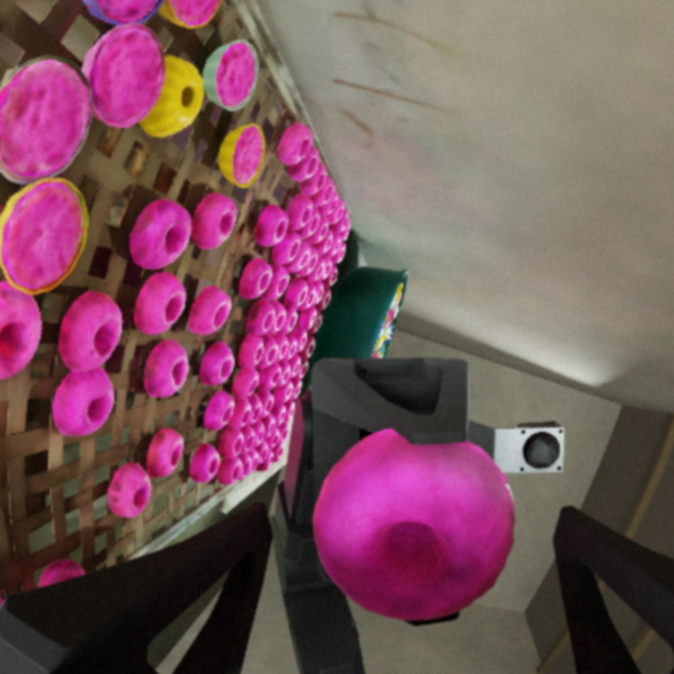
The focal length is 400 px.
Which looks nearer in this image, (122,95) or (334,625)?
(122,95)

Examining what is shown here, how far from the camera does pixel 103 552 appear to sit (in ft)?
1.080

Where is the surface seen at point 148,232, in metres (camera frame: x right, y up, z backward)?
(-0.146, 0.077, -0.274)

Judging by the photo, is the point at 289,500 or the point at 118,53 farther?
the point at 289,500

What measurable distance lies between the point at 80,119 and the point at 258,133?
0.219 meters

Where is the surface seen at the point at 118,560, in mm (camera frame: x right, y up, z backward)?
(-259, -251, -361)

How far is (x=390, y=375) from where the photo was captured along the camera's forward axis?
0.543ft

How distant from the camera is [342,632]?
0.433 metres

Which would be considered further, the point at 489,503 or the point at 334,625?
the point at 334,625

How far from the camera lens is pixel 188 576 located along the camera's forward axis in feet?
0.213

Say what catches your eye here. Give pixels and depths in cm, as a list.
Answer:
- pink ring [173,357]: 36.5 cm
- pink filling [29,137]: 13.9 cm
- filled pink container [86,68]: 15.5 cm

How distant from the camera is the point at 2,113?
11.9 cm

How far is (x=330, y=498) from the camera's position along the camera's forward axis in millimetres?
97

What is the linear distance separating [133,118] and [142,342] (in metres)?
0.203

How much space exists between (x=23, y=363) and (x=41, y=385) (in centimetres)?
5.5

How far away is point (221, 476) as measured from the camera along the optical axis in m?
0.608

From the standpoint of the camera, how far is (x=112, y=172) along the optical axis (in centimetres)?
23.4

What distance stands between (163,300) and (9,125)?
0.654 feet
